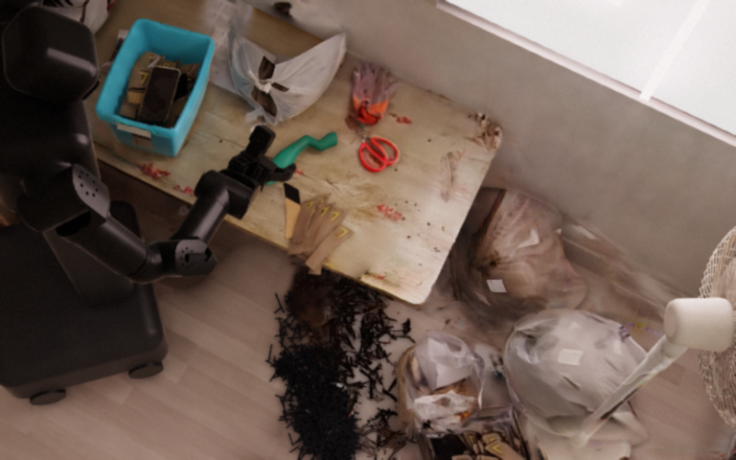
How far apart, point to point, are the brown strap at pixel column 309, row 240 and the black scraps at pixel column 325, row 385? Round it. 2 feet
The brown strap at pixel column 309, row 240 and the black scraps at pixel column 325, row 385: which one is nearer to the camera? The brown strap
What's the camera depth reading for pixel column 31, row 389? Round it. 9 feet
